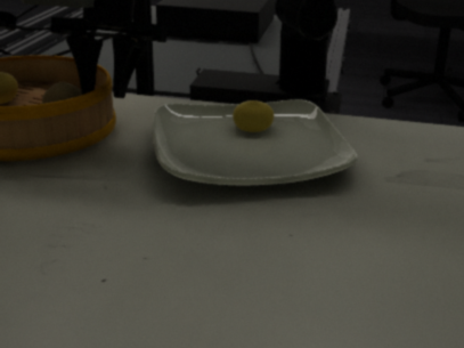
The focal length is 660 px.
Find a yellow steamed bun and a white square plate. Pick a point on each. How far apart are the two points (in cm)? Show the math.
Yellow steamed bun: pixel (254, 122), depth ≈ 85.2 cm
White square plate: pixel (232, 161), depth ≈ 78.2 cm
Gap in the image plane ≈ 5.6 cm
Depth gap = 85.2 - 78.2 = 7.0 cm
Distance = √(gap in the image plane² + depth gap²) = √(5.6² + 7.0²) = 9.0 cm
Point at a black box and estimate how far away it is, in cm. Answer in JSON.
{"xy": [210, 23], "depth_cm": 145.0}
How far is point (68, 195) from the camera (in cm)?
70.2
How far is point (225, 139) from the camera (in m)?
0.840
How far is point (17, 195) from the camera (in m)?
0.696
